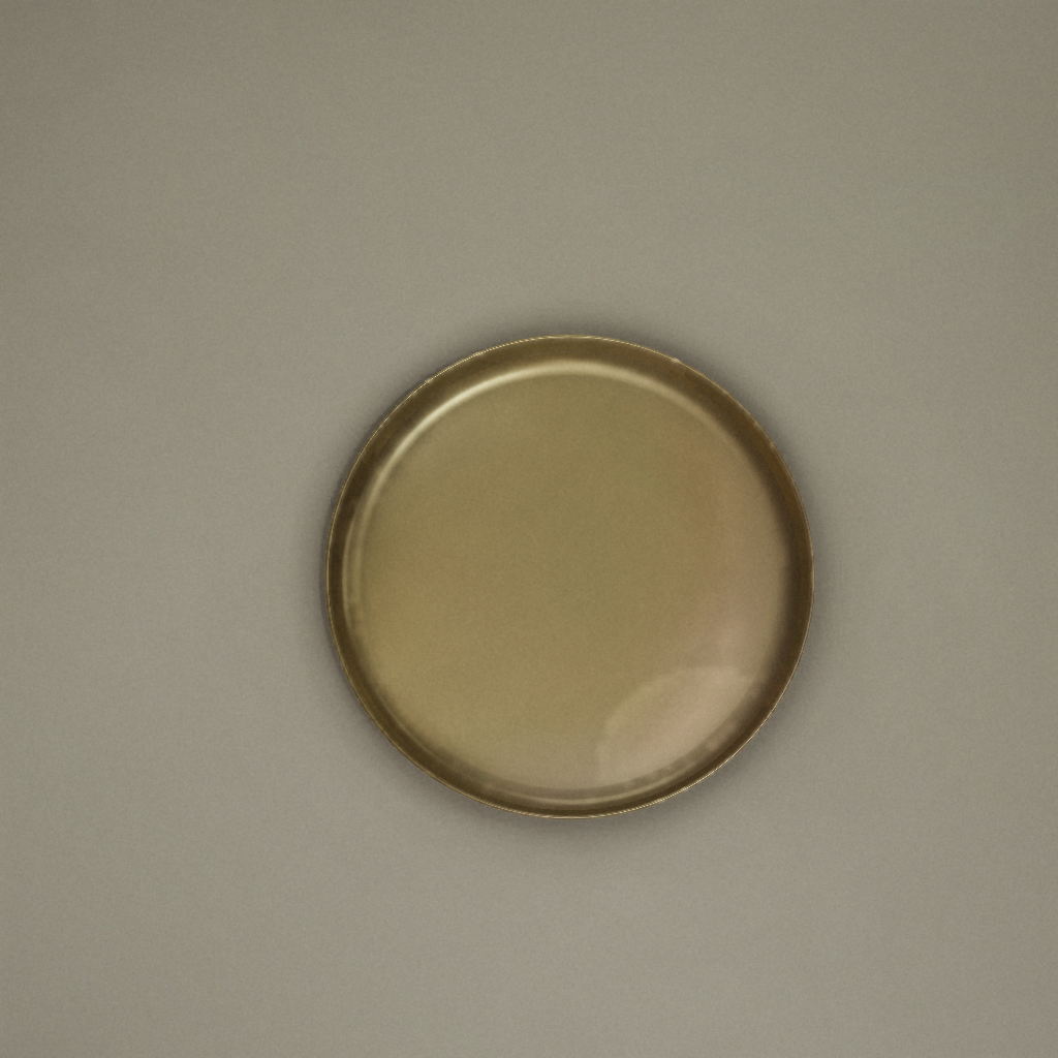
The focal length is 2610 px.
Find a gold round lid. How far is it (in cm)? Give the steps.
Pixel: (581, 607)
Edges: (324, 577), (815, 577)
Size in pixels = 815 − 324 = 491 px
True size ≈ 6.7 cm
Depth = focal length × true size ÷ size in pixels = 2610 × 6.7 ÷ 491 = 35.6 cm
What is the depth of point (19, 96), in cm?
37.2
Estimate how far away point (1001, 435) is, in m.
0.362
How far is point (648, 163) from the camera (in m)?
0.369
